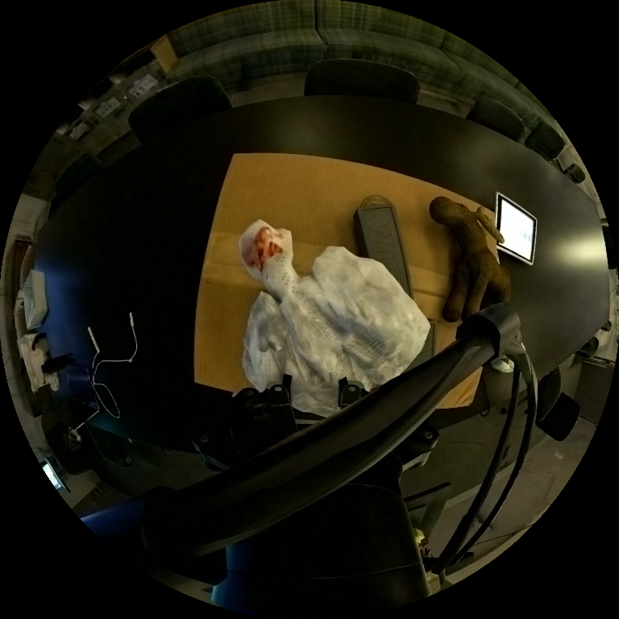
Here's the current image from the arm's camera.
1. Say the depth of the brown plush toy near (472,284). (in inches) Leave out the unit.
9.0
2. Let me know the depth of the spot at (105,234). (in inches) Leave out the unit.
20.4
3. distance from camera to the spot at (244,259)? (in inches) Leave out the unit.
6.1
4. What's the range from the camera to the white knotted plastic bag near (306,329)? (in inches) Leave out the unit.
5.9
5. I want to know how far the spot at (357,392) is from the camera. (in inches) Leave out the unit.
5.2
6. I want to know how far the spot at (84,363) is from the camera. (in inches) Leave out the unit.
21.6
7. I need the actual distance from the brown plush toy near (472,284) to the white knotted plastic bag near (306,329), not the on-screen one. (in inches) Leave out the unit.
9.4
